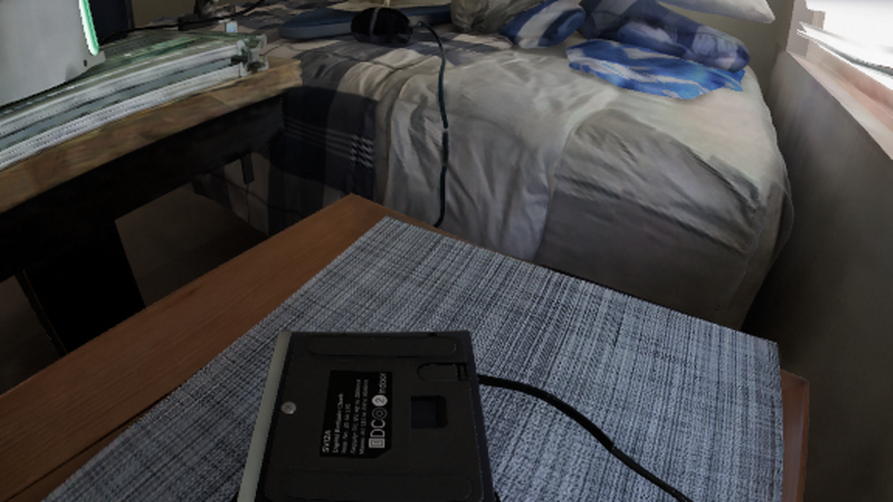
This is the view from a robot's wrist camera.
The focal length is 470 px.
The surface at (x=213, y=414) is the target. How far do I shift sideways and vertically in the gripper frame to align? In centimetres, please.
left: 8.8, up: 1.4
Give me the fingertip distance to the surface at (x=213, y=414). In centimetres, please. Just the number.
10.5
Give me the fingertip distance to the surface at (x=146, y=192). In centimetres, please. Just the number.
34.7
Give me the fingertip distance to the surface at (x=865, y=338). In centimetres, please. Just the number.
43.3
